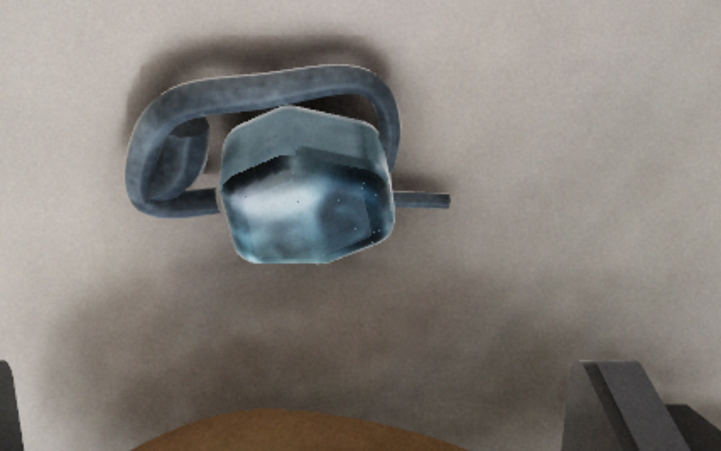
1. I'm checking: the dark gadget seen at (313, 161) further than 3 in from the camera? Write 1 for yes and 0 for no.
1
2. Tell me how far into the scene the spot at (135, 331) sits, measured from the camera.
9.4 in
3. Tell me which of the spot at (161, 205) and the spot at (235, 277) is more distant from the lens.
the spot at (235, 277)
4. the depth at the spot at (76, 48)?
7.1 in
5. Work out which of the spot at (477, 397) and the spot at (34, 291) is closer to the camera.
the spot at (34, 291)
6. depth of the spot at (319, 39)
7.1 in
